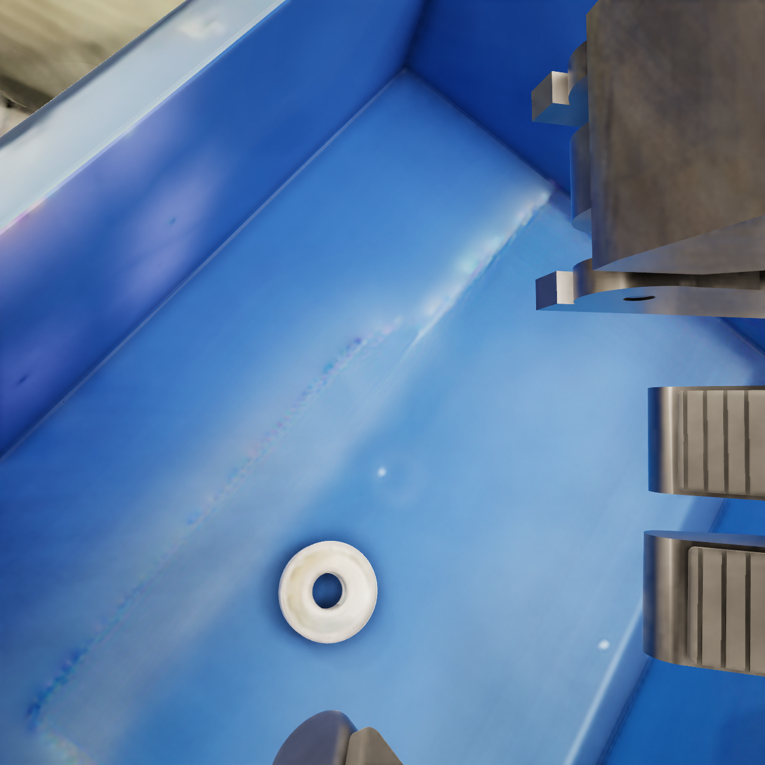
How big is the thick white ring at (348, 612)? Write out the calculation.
Real size ≈ 3.7 cm
Edge pixels: (327, 541), (327, 642)
Size in pixels = 642 − 541 = 101 px
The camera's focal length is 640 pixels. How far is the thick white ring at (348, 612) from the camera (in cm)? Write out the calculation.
Depth = focal length × real size ÷ size in pixels = 640 × 3.7 ÷ 101 = 23.4 cm
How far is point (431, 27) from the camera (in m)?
0.314
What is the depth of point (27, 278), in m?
0.178
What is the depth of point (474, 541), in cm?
27.5
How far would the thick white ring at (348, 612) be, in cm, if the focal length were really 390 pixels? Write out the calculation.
Depth = focal length × real size ÷ size in pixels = 390 × 3.7 ÷ 101 = 14.3 cm
